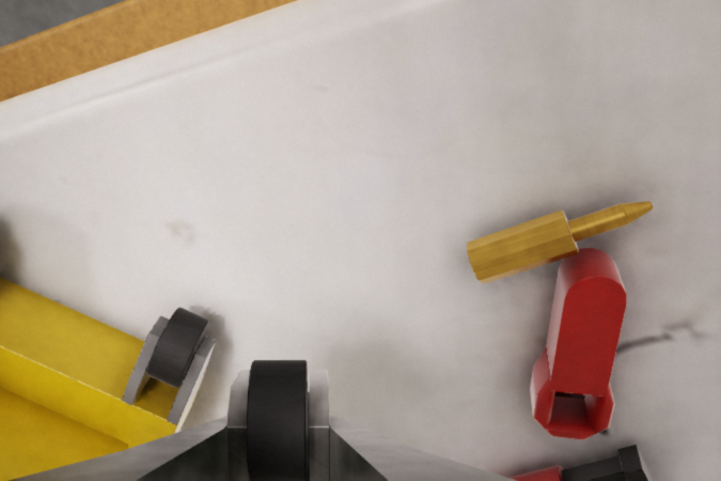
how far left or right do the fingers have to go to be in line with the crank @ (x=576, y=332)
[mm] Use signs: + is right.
+81
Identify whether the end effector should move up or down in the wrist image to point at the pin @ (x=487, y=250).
up
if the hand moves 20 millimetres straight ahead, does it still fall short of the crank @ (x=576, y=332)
Yes
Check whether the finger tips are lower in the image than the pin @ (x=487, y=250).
Yes
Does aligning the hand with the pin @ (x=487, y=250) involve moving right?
Yes
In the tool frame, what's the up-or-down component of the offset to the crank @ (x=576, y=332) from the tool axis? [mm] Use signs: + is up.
+2
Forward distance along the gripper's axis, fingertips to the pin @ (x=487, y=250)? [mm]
56
